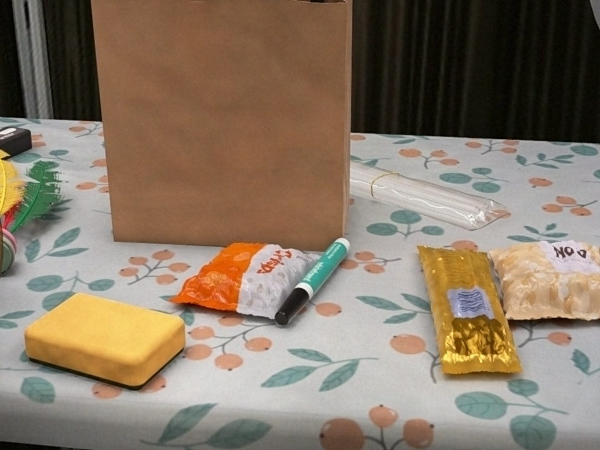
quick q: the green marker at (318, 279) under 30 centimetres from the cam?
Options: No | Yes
No
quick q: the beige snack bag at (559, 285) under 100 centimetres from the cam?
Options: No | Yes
Yes
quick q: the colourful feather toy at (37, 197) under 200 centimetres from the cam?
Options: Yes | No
Yes
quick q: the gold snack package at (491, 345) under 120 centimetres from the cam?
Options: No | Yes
Yes
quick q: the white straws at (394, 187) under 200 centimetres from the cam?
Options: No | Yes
Yes
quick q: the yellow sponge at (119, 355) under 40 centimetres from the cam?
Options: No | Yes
No
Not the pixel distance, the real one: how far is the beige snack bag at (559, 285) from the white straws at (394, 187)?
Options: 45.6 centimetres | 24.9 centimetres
24.9 centimetres
